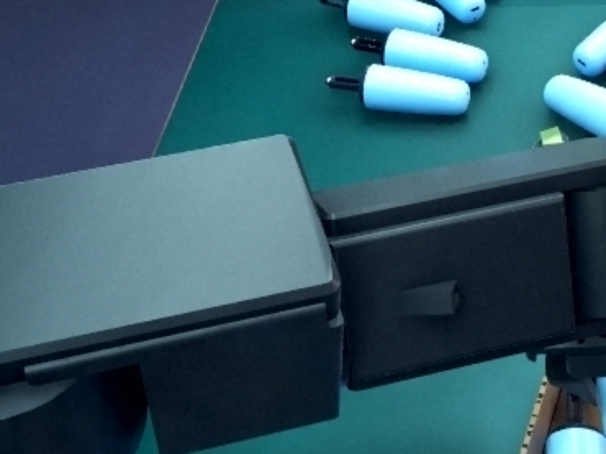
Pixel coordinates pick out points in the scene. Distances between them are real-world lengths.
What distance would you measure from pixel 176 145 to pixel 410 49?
234mm

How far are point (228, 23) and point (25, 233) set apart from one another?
2.583ft

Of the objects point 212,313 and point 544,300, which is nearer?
point 212,313

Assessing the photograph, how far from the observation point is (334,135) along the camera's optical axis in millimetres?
1041

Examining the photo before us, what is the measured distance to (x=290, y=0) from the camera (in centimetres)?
119.1

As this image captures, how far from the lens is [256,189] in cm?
44.0

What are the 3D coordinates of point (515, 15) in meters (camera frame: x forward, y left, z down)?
(1.101, -0.205, -0.205)

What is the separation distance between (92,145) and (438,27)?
1.499 m

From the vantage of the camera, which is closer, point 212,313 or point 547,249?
point 212,313

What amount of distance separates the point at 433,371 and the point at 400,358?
21mm

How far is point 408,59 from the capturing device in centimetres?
104.7

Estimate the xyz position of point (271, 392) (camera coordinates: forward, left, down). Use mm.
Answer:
(452, 12, 65)

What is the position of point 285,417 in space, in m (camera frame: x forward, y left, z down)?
(0.470, 0.007, 0.078)

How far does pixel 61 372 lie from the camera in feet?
1.328

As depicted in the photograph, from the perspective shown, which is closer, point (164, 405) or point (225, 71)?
point (164, 405)

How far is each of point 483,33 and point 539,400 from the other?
0.457 metres

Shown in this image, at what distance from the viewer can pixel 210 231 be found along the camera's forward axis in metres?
0.428

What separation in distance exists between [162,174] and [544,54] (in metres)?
0.685

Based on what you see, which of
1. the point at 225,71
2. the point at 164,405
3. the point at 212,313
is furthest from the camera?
the point at 225,71

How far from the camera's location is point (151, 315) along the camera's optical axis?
0.405 m

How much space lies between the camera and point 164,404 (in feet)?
1.438

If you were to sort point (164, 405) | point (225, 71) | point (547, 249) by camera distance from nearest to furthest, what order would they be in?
1. point (164, 405)
2. point (547, 249)
3. point (225, 71)

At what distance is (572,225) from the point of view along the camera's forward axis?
48.1 cm
